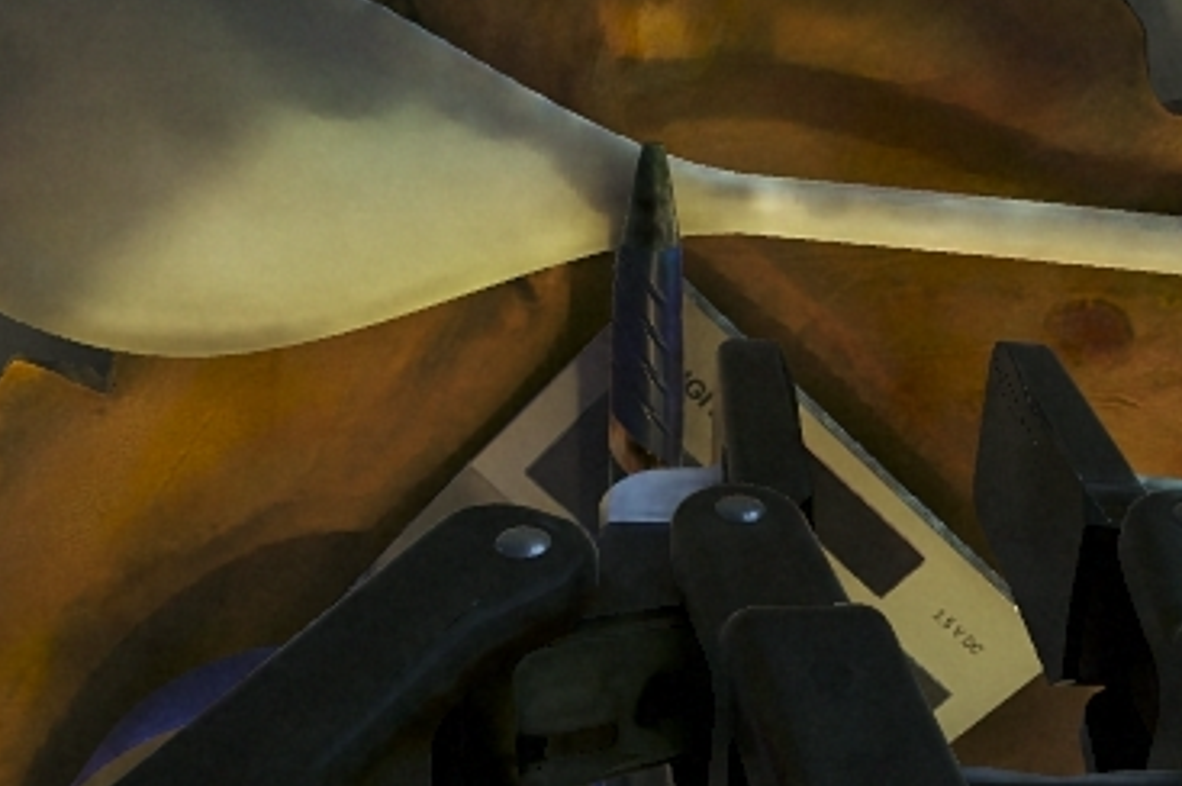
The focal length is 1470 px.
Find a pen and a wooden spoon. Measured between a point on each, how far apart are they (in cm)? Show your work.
Pen: pixel (639, 378), depth ≈ 21.9 cm
Wooden spoon: pixel (33, 146), depth ≈ 21.3 cm
Offset in the image plane ≈ 9.4 cm
Depth offset = 21.9 - 21.3 = 0.6 cm
Straight-line distance = sqrt(offset in the image plane^2 + depth offset^2) = sqrt(9.4^2 + 0.6^2) = 9.4 cm
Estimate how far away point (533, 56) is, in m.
0.233
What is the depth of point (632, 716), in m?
0.121
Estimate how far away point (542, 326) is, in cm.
25.2
